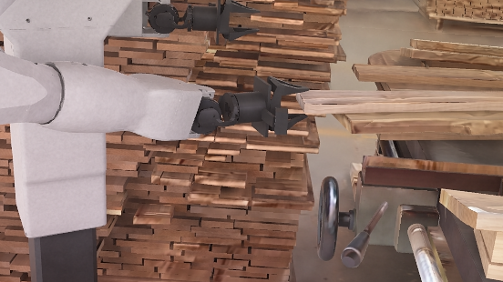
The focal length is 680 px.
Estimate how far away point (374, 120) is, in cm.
128.9
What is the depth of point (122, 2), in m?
1.239
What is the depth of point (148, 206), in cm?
208.3
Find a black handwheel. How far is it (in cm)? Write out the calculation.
Position in the image: (330, 200)
Edge pixels: (335, 179), (335, 247)
Size in the image = 247 - 179 = 68 px
Real size ≈ 11.4 cm
Distance from the camera = focal length · real size / size in the image = 680 · 11.4 / 68 = 114.0 cm
